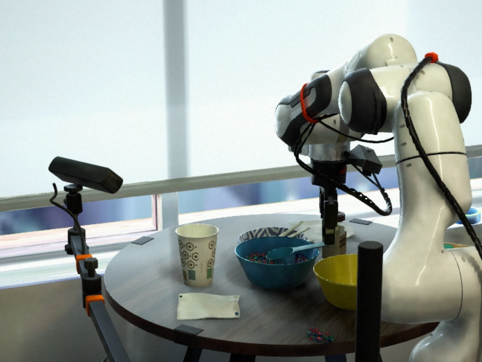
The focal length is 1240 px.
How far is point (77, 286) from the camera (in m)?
3.188
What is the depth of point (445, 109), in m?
1.895
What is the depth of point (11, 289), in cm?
312.6
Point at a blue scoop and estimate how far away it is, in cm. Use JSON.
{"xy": [281, 255], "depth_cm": 260.6}
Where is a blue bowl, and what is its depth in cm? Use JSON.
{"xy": [276, 276], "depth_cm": 249.7}
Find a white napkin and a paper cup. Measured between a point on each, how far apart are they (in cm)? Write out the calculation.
White napkin: pixel (219, 305), depth ≈ 242.6 cm
Paper cup: pixel (190, 247), depth ≈ 250.4 cm
Difference in the image plane ≈ 12.7 cm
Depth difference = 250.4 − 242.6 = 7.8 cm
Straight-line distance = √(difference in the image plane² + depth difference²) = √(12.7² + 7.8²) = 14.9 cm
